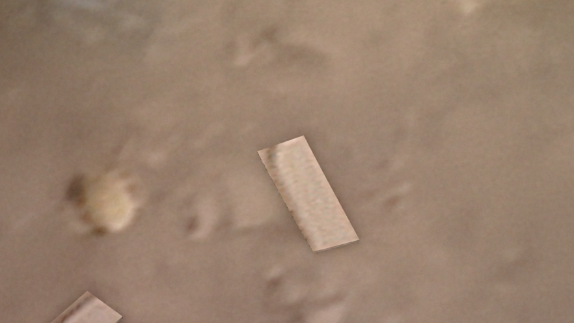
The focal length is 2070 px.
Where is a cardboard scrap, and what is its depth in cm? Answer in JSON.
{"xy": [296, 155], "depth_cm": 103.8}
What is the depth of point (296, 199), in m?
1.024
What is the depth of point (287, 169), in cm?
103.4
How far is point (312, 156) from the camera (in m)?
1.037
